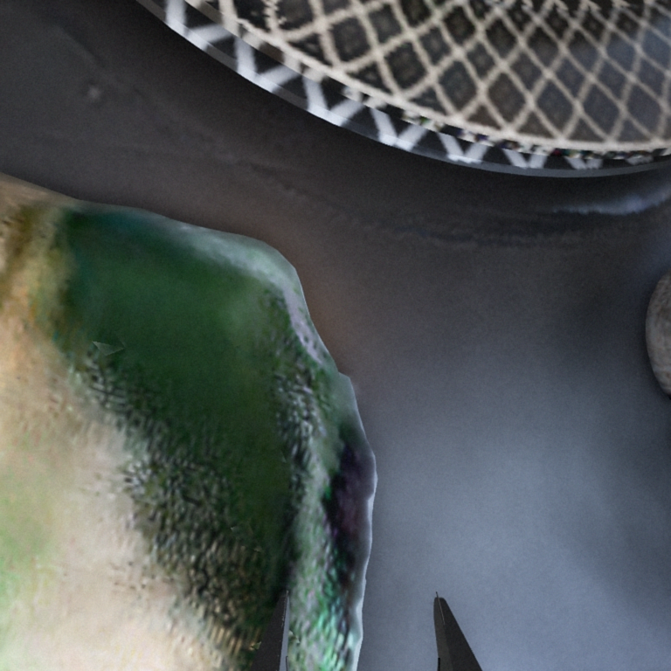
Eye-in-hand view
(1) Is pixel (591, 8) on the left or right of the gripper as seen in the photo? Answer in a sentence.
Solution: Aligning the TCP with pixel (591, 8) requires a shift to the right.
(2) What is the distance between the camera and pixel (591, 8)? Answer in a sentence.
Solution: Seen from the camera, pixel (591, 8) lies at a depth of 116 mm.
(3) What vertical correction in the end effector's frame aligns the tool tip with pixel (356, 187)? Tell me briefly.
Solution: It's 73 mm up in the gripper's frame.
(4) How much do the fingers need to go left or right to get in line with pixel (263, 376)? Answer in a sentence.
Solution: Measured sideways from the fingers, the position of pixel (263, 376) is 20 mm to the left.
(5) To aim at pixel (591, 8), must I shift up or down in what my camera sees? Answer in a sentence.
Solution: Going by the hand-eye camera, the hand must shift toward pixel (591, 8) up.
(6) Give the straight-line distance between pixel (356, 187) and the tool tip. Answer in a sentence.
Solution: The Euclidean distance from the gripper fingertips to pixel (356, 187) is 93 mm.
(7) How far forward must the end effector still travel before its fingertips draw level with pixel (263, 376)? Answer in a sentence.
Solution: The axial distance from the jaws to pixel (263, 376) is 26 mm.
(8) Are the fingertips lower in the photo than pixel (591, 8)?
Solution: Yes.
